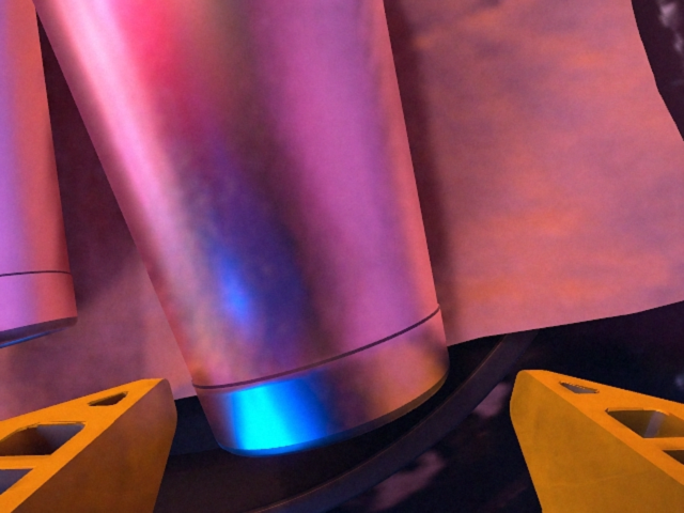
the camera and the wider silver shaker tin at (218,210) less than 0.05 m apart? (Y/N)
N.
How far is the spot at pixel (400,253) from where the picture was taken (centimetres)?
Approx. 8.0 cm.
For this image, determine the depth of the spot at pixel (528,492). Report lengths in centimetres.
Approx. 13.3 cm.
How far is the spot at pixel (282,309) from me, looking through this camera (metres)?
Approx. 0.071 m.
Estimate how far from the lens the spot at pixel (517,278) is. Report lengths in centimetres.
Approx. 12.4 cm.
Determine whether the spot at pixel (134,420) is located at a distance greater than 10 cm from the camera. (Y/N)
N.
